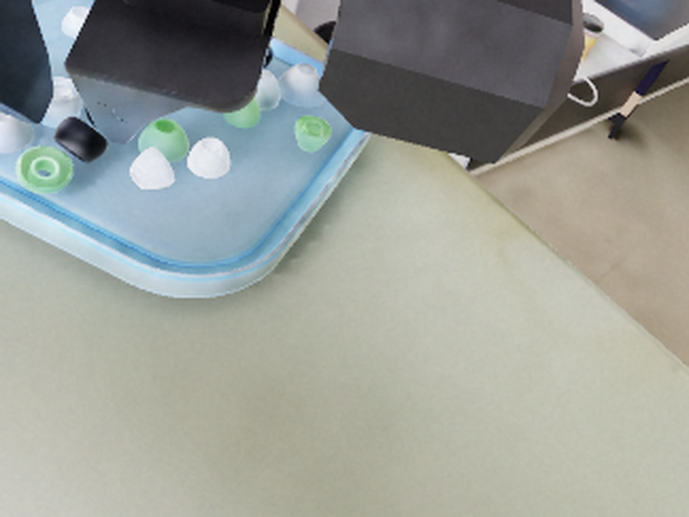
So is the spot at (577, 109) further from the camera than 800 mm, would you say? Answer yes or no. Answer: Yes.
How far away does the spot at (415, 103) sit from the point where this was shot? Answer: 92 mm.
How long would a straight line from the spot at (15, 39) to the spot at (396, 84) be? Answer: 101 mm.
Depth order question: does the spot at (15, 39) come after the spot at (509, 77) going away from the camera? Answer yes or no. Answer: Yes.
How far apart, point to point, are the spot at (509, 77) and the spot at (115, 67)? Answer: 63 mm.
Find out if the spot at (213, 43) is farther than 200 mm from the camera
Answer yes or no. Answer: No.
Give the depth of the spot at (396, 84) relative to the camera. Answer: 89 mm.
